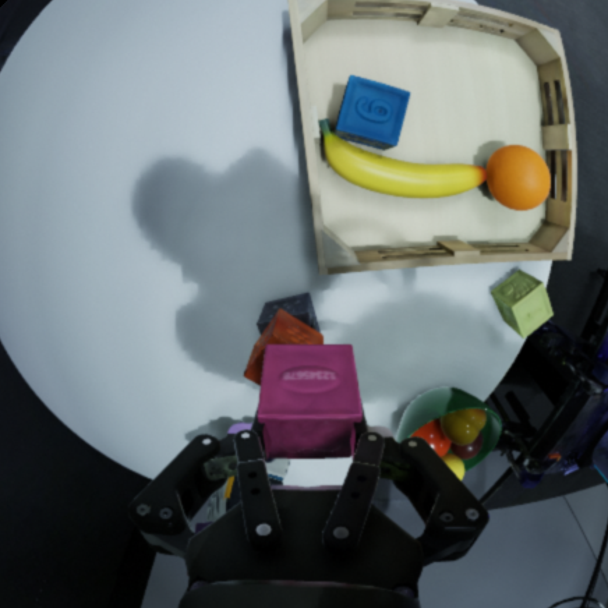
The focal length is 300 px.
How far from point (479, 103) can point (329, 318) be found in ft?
1.010

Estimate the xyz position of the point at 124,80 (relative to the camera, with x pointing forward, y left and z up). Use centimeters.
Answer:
(24.9, 21.6, 26.6)

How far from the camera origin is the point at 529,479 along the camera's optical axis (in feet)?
1.183

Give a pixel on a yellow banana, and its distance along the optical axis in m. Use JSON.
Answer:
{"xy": [435, 176], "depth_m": 0.250}

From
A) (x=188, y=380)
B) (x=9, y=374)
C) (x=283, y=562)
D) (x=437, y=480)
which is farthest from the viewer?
(x=9, y=374)

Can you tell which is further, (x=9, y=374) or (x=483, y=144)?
(x=9, y=374)

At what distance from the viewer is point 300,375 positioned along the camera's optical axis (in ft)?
0.542

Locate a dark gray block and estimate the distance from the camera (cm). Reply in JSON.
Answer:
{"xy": [299, 307], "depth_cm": 31.7}

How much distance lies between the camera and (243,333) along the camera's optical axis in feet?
1.218

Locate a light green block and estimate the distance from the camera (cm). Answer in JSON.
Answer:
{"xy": [516, 310], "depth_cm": 28.6}

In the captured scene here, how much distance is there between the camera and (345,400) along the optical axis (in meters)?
0.153

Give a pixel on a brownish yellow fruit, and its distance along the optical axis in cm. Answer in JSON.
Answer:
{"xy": [456, 424], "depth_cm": 31.0}

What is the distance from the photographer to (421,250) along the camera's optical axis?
1.005ft

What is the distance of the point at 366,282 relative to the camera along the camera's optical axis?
0.338m

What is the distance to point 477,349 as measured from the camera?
0.367m

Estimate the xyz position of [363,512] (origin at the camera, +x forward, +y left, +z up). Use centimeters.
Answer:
(8.5, -1.9, -7.1)

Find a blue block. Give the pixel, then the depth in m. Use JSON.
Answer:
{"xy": [374, 106], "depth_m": 0.215}

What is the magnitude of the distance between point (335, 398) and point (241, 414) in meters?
0.315

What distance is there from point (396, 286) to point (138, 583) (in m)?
1.532

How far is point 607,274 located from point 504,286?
1.322m

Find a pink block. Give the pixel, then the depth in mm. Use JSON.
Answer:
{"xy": [311, 427], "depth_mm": 152}

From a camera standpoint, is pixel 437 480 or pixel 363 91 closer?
pixel 437 480

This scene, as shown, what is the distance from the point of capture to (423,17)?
0.633ft
